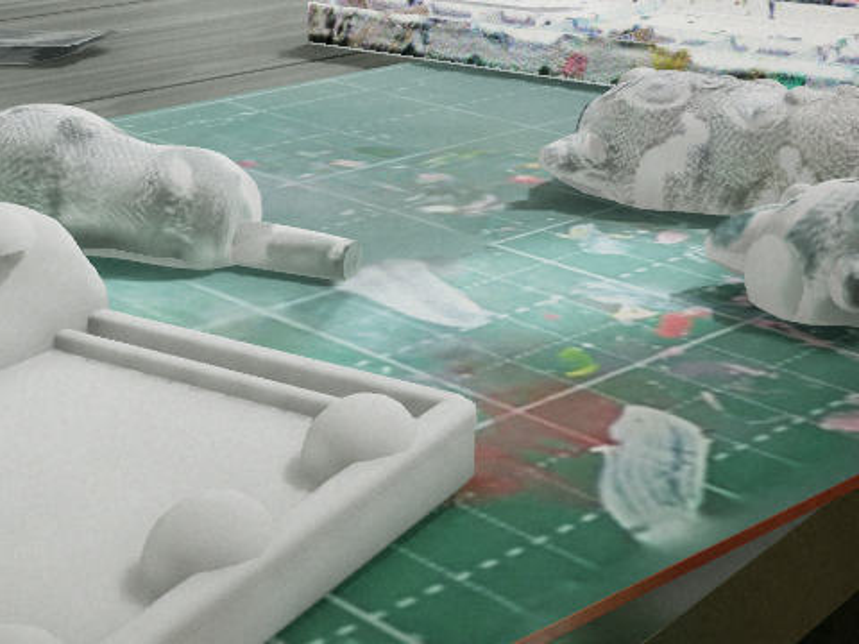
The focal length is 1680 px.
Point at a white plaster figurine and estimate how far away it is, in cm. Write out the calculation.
Location: (183, 226)
Endpoints: (141, 262), (178, 146)
Span in pixels = sqrt((178 - 141)^2 + (262 - 146)^2) = 122 px
Real span: about 2.9 cm
Distance = focal length * real span / span in pixels = 1680 * 2.9 / 122 = 39.9 cm
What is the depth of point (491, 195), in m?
0.460
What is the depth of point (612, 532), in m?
0.273
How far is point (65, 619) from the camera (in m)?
0.227
